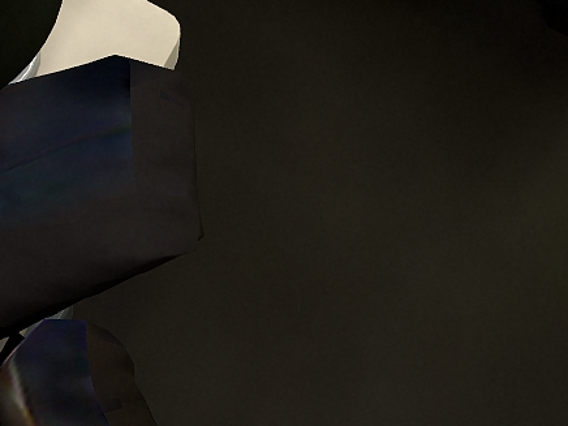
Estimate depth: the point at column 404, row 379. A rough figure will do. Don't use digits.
one hundred sixty-three centimetres

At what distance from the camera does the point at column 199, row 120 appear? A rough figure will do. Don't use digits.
one hundred sixty-seven centimetres

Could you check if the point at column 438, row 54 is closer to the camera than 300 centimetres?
yep

